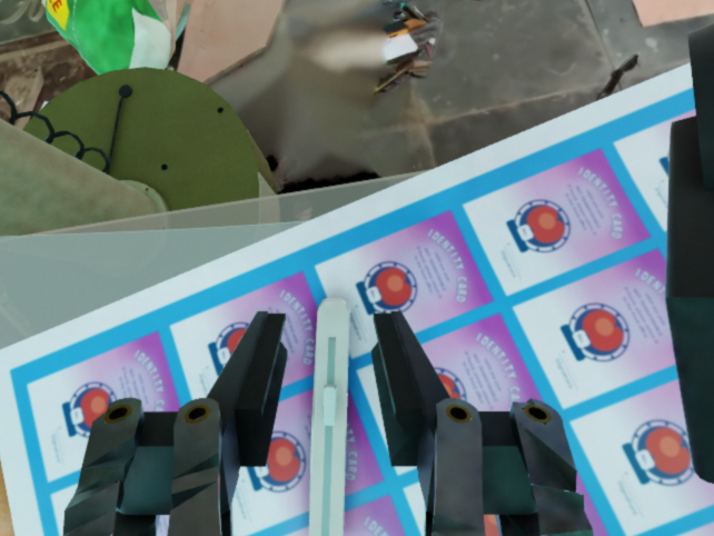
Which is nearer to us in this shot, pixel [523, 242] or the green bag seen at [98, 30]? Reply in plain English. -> Of the two, pixel [523, 242] and the green bag seen at [98, 30], the one nearest the camera is pixel [523, 242].
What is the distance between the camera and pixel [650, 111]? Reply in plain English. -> In this image, the depth of pixel [650, 111] is roughly 19.0 cm.
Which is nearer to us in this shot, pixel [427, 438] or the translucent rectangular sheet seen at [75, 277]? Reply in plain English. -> Of pixel [427, 438] and the translucent rectangular sheet seen at [75, 277], the one in front from the camera's view is pixel [427, 438].
